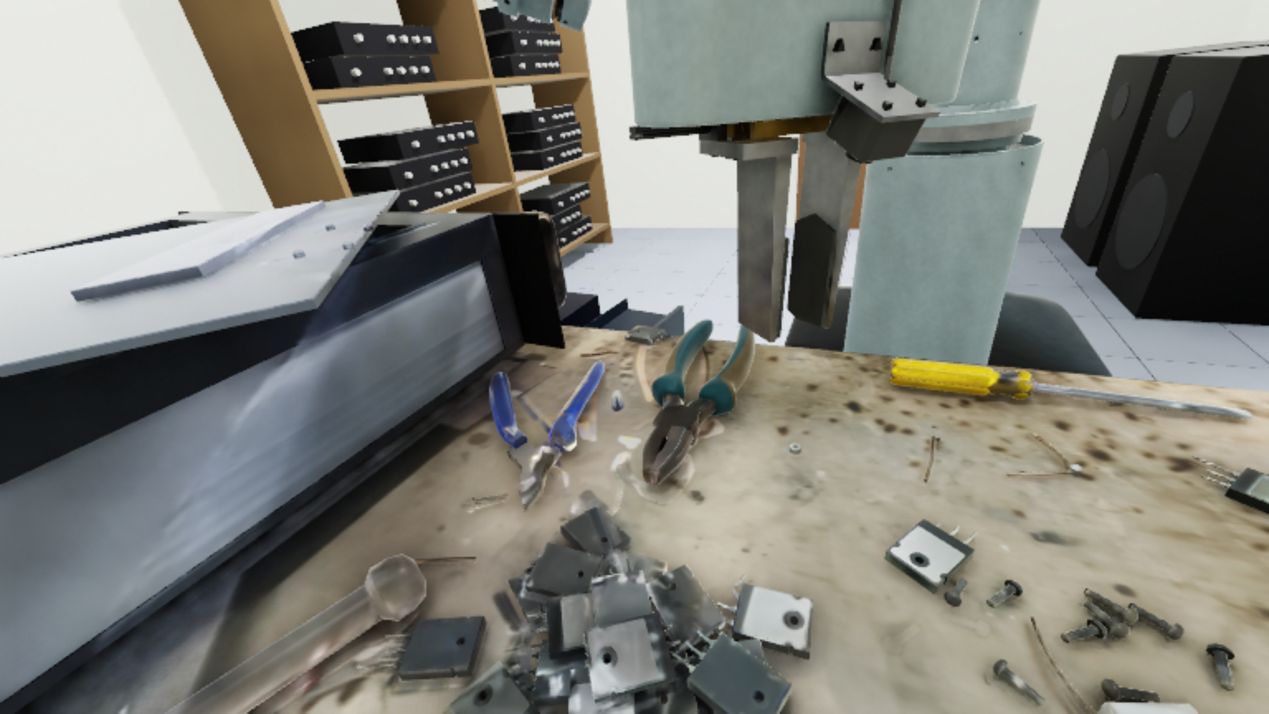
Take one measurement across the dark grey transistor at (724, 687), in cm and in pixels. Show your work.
Physical size ~ 2.0 cm
Opposite edges: (710, 707), (750, 653)
Size in pixels = sqrt((750 - 710)**2 + (707 - 653)**2) = 67 px
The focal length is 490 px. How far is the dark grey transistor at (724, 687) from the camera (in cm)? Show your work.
Depth = focal length * physical size / size in pixels = 490 * 2.0 / 67 = 14.6 cm
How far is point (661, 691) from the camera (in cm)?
15.7
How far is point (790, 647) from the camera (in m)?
0.166
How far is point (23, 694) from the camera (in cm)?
17.0
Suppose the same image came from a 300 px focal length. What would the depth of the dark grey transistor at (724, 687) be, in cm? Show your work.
Depth = focal length * physical size / size in pixels = 300 * 2.0 / 67 = 9.0 cm
